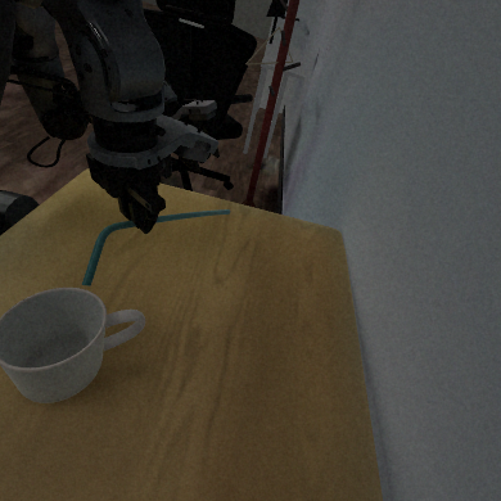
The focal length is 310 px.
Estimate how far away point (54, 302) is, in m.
0.36
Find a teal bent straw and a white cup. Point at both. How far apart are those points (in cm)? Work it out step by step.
Teal bent straw: pixel (102, 239), depth: about 30.0 cm
White cup: pixel (62, 356), depth: about 38.0 cm
Gap across the image: about 18.2 cm
Depth gap = 38.0 - 30.0 = 8.0 cm
Distance = sqrt(gap across the image^2 + depth gap^2) = sqrt(18.2^2 + 8.0^2) = 19.9 cm
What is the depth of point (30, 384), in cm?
30.9
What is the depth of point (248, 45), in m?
1.44
